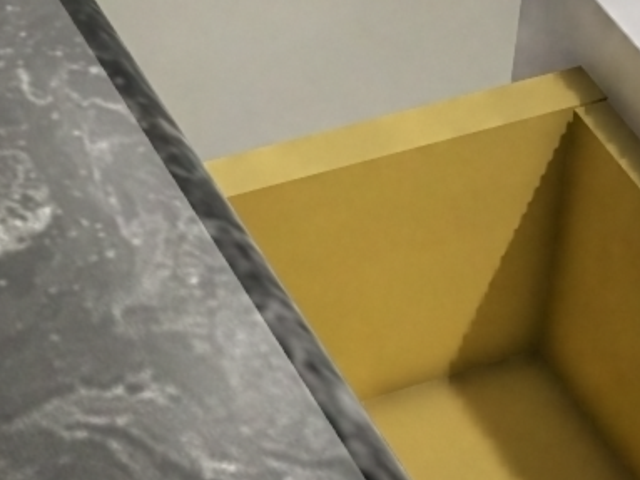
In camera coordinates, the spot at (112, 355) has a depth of 44.6 centimetres.
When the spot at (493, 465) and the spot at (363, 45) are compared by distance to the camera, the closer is the spot at (493, 465).
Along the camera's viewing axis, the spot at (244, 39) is 194.9 centimetres out.
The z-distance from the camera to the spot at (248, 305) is 45.7 centimetres.
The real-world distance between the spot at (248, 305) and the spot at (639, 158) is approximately 17.8 centimetres.
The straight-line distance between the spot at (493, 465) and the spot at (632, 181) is 8.4 centimetres.
